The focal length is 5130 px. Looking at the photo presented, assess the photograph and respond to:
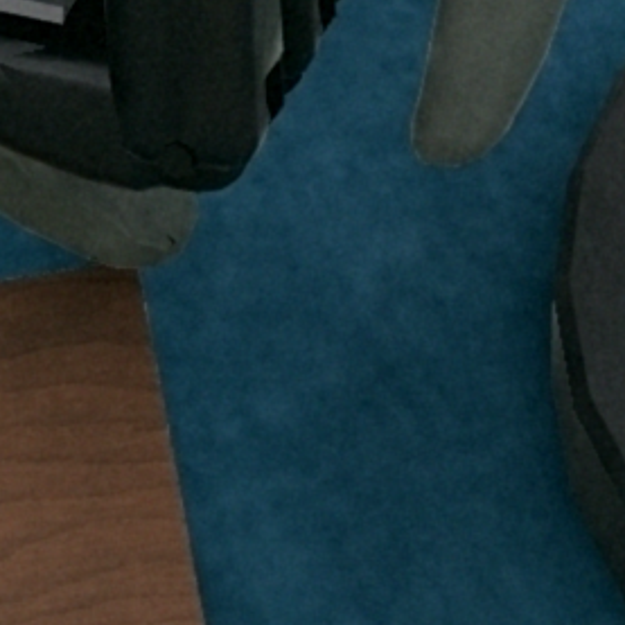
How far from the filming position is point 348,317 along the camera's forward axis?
700 millimetres

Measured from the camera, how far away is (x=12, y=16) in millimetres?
552

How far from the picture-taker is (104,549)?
2.014 feet

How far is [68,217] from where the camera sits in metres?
0.62

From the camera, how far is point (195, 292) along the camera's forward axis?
70.3 cm

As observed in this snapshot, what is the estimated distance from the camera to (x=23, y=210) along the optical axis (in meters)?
0.62

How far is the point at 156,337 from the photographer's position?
2.295 ft

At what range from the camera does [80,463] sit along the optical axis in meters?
0.62

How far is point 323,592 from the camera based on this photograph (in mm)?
676

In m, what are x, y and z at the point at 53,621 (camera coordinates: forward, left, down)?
(0.608, 0.031, 0.037)
